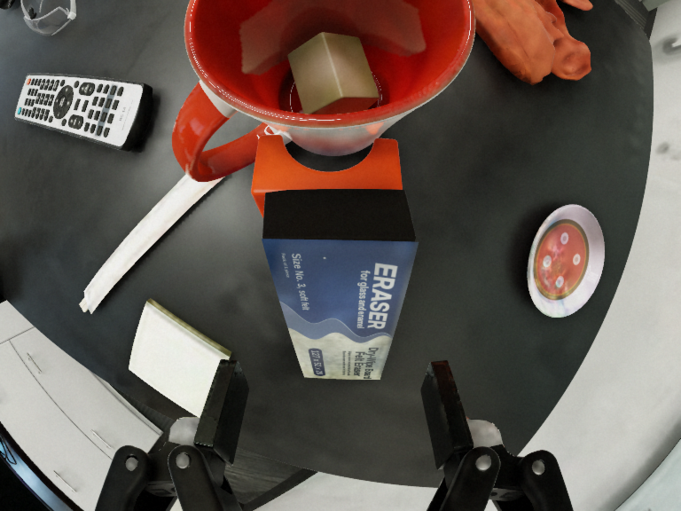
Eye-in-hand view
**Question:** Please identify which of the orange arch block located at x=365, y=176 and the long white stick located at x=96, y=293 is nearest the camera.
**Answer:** Depth-wise, of the orange arch block located at x=365, y=176 and the long white stick located at x=96, y=293, the nearer is the orange arch block.

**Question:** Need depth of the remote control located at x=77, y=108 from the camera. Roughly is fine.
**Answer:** The distance from the camera to the remote control located at x=77, y=108 is 0.14 m.

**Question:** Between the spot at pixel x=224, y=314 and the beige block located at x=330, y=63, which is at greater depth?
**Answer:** Of the spot at pixel x=224, y=314 and the beige block located at x=330, y=63, the one farther from the camera is the spot at pixel x=224, y=314.

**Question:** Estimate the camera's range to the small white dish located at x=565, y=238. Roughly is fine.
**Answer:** The distance between the lens and the small white dish located at x=565, y=238 is 0.18 m.

